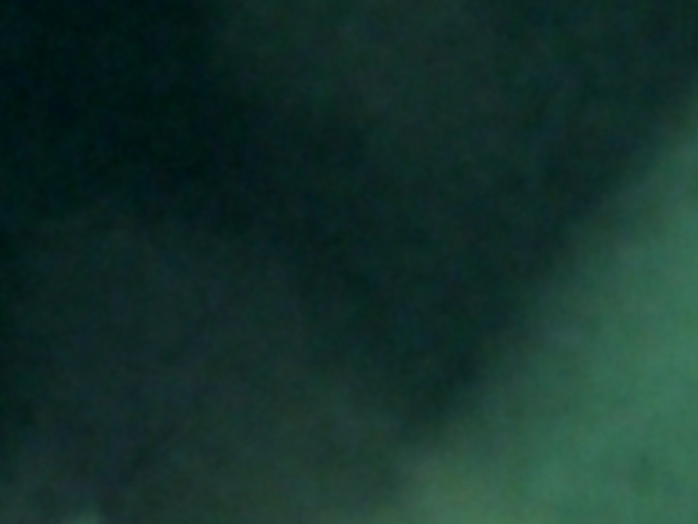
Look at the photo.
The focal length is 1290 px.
[request] the camera and point (449, 465) less than 0.5 metres apart?
[reply] No.
[request] the camera and point (258, 465) less than 2.4 metres apart?
[reply] Yes.
[request] the camera and point (437, 106) less than 2.2 metres apart?
[reply] Yes.
[request] the camera and point (21, 335) less than 0.4 metres apart?
[reply] No.
